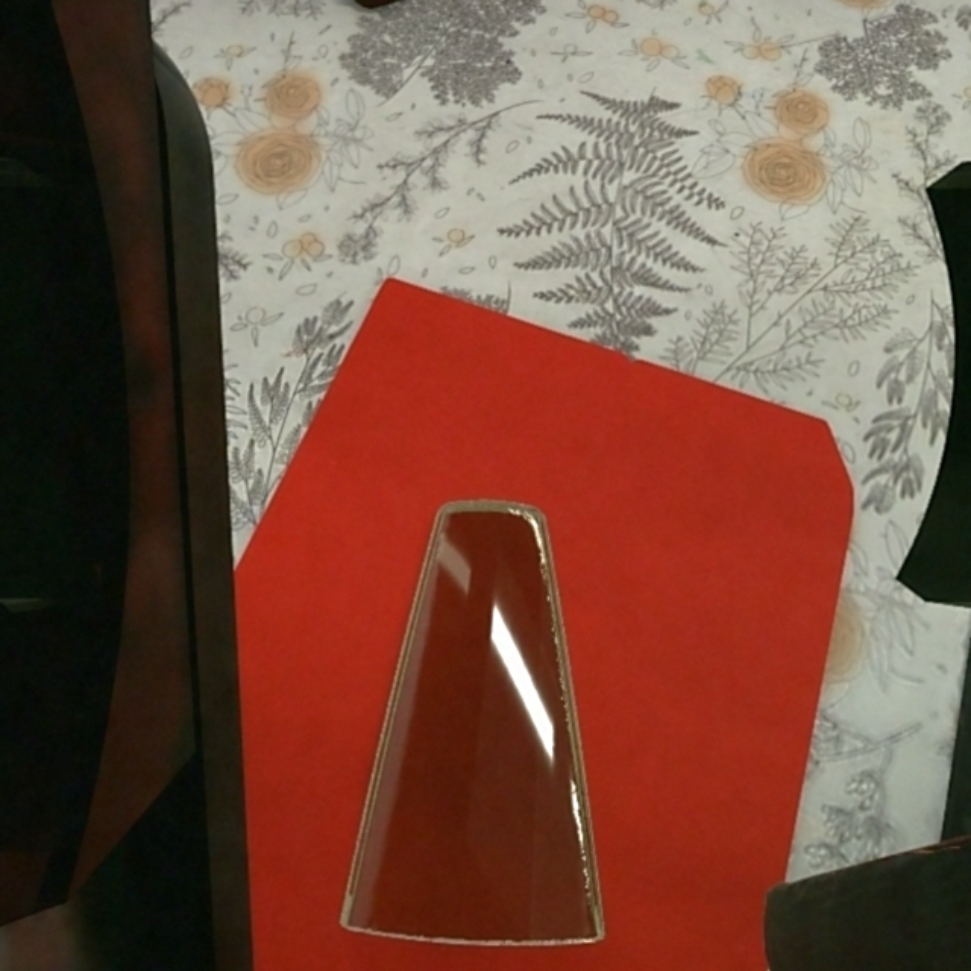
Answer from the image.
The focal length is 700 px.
Q: Please report the distance between the lens and the point at <612, 67>. Report lengths in mm.
A: 353 millimetres
Q: Please report the distance between the lens and the point at <396, 586>. Report lengths in mm.
A: 253 millimetres
Q: Please report the distance between the lens and the point at <290, 499>. Report lengths in mm.
A: 264 millimetres
Q: left or right of the gripper, the point at <290, 499>?
A: Left
Q: Does the point at <396, 586> sit on the left-hand side of the gripper in this picture?
A: Yes
Q: What is the two-direction offset between the gripper axis and the point at <612, 67> in mm?
A: 64 millimetres to the right, then 237 millimetres up
Q: How much should the hand move up or down, in its own frame, to line up with the point at <290, 499> in mm?
A: 34 millimetres up
